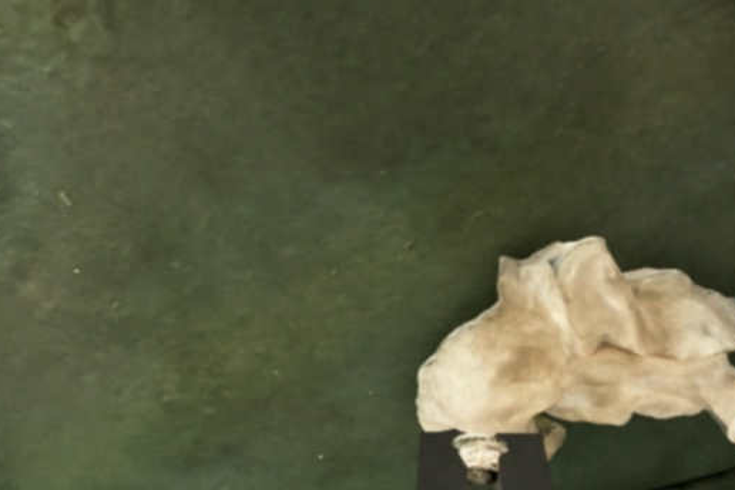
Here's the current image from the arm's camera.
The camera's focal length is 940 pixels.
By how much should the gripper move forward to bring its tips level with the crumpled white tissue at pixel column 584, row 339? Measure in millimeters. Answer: about 36 mm
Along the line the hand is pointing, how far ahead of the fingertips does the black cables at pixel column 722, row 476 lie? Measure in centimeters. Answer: about 8.3 cm
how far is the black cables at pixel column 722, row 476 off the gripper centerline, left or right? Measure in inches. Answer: 2.8 in right
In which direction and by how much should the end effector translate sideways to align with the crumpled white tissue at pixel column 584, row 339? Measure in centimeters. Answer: 2.2 cm right
